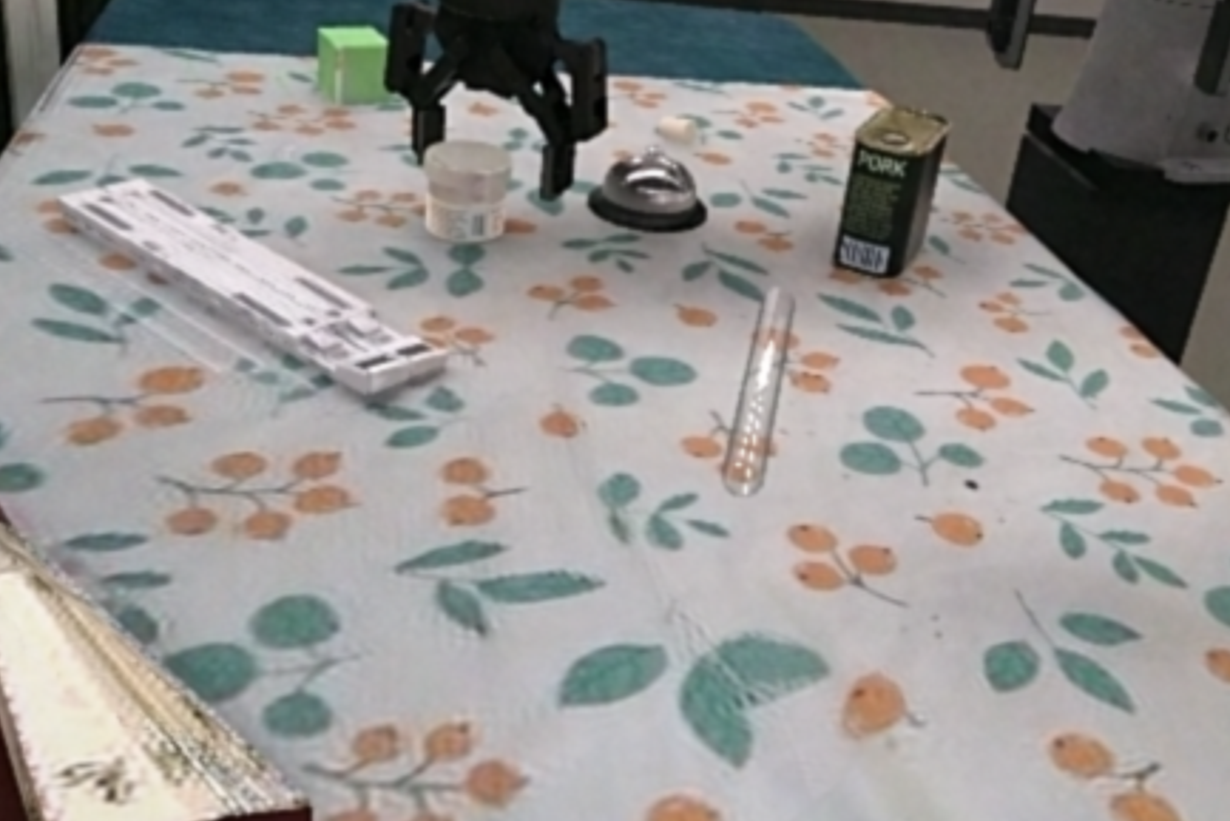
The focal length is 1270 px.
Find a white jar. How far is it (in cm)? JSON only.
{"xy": [487, 208], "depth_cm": 79.4}
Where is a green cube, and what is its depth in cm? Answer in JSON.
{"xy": [347, 55], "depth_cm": 99.1}
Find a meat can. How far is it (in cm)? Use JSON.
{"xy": [887, 180], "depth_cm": 81.1}
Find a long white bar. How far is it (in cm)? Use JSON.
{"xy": [169, 231], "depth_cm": 72.7}
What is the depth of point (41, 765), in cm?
36.1
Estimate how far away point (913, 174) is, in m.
0.810
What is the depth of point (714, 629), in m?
0.504
